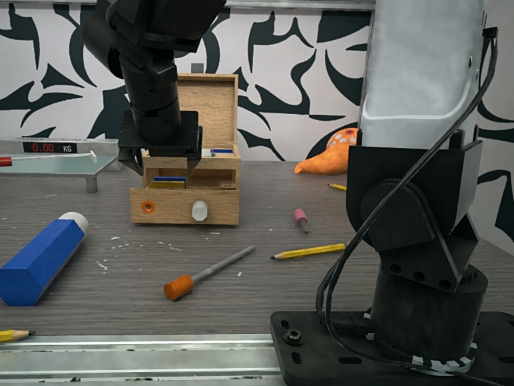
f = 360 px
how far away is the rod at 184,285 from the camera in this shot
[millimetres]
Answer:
349 mm
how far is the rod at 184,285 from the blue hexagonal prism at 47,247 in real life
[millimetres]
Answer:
145 mm
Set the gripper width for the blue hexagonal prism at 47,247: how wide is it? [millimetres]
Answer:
45 mm
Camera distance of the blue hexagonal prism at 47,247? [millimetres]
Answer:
362 mm
